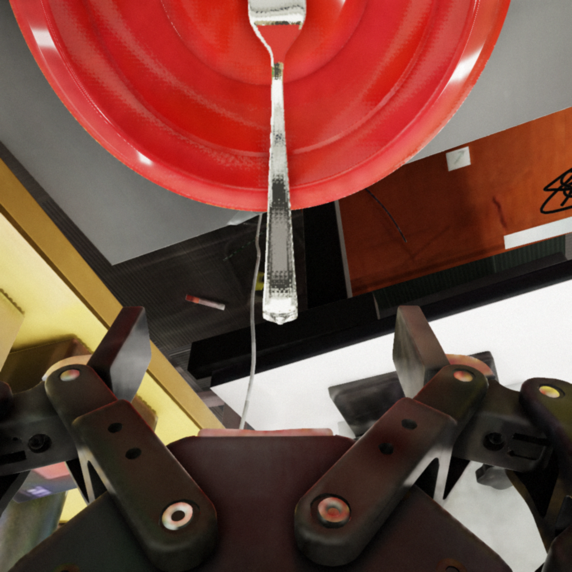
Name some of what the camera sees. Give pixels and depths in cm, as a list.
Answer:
- fork (273, 33): 20.1 cm

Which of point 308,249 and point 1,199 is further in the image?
point 308,249

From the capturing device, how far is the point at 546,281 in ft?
1.509

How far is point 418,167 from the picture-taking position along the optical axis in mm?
1089

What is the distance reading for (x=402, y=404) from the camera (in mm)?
101

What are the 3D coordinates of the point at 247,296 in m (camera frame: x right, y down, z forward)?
(-0.112, 0.032, 1.375)

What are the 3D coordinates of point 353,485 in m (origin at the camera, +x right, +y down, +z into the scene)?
(0.012, 0.035, 0.081)

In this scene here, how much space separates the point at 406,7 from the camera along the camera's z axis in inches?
7.47

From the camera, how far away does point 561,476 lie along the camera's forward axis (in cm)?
9.7

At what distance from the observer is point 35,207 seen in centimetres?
28.3

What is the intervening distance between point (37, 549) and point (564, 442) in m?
0.102

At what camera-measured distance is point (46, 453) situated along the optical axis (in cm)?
11.8

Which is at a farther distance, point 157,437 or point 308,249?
point 308,249

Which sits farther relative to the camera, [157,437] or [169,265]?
[169,265]

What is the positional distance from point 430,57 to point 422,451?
15.8cm

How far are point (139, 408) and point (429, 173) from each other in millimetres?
926

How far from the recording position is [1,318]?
0.293 meters

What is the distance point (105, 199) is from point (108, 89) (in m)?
0.100
